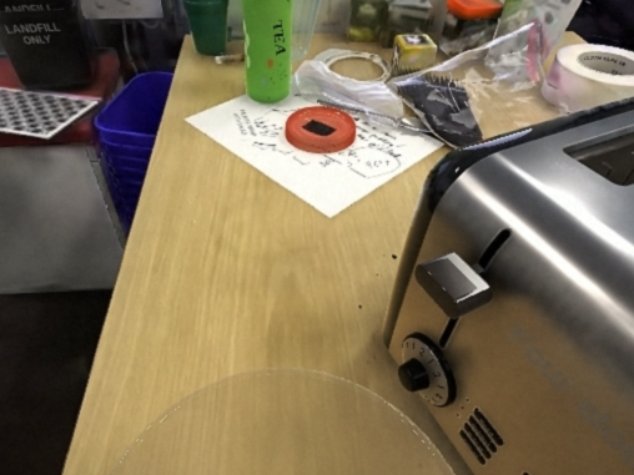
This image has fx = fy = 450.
Question: Tell me which of the white paper sheet seen at (252, 126) and the point at (563, 132) is more distant from the lens.
Answer: white paper sheet seen at (252, 126)

Question: What depth does the camera see the point at (226, 115) at (inches)? Roughly is fine. Number only.
Answer: 25

Question: Along the viewing direction, how far away is the point at (599, 253) (inches)? Roughly is fine. Number only.
Answer: 8

Question: Camera-wise, the point at (613, 247) or the point at (45, 326), which is closer?
Answer: point at (613, 247)

Question: What distance is the point at (558, 359) from the camera at (inches)? Roughly is fine. Number only.
Answer: 8

Question: Estimate the distance between the camera and the point at (577, 227). I need it in inches. Roughly is fine. Number only.
Answer: 8

Question: How far is the white paper sheet seen at (252, 126) from the point at (563, 132) (inches)? Roughly is fine. Number only.
Answer: 17

